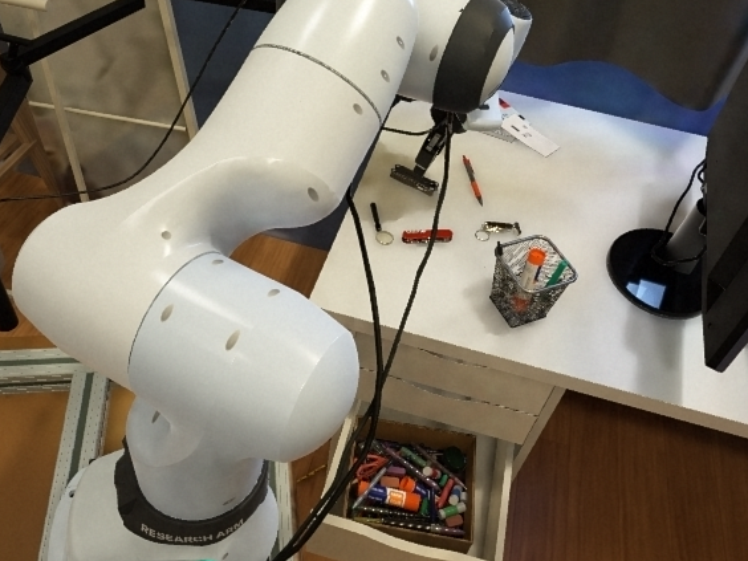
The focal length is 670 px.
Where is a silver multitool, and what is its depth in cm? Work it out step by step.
Pixel: (413, 178)
Endpoints: (391, 169), (436, 190)
Apparent size = √((436 − 391)² + (190 − 169)²) = 50 px
Actual size ≈ 9.6 cm
Depth = focal length × actual size ÷ apparent size = 670 × 9.6 ÷ 50 = 128.6 cm
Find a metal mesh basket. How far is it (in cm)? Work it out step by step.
Pixel: (500, 299)
Endpoints: (493, 302), (561, 253)
Apparent size = √((561 − 493)² + (302 − 253)²) = 84 px
Actual size ≈ 13.3 cm
Depth = focal length × actual size ÷ apparent size = 670 × 13.3 ÷ 84 = 106.1 cm
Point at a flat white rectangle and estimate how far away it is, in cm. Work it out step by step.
Pixel: (524, 130)
Endpoints: (505, 118), (552, 153)
Apparent size = √((552 − 505)² + (153 − 118)²) = 59 px
Actual size ≈ 12.9 cm
Depth = focal length × actual size ÷ apparent size = 670 × 12.9 ÷ 59 = 146.5 cm
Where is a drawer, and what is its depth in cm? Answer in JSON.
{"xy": [410, 394], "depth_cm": 117.6}
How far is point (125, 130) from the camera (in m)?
1.585
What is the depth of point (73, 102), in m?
1.552
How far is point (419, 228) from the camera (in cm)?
119.4
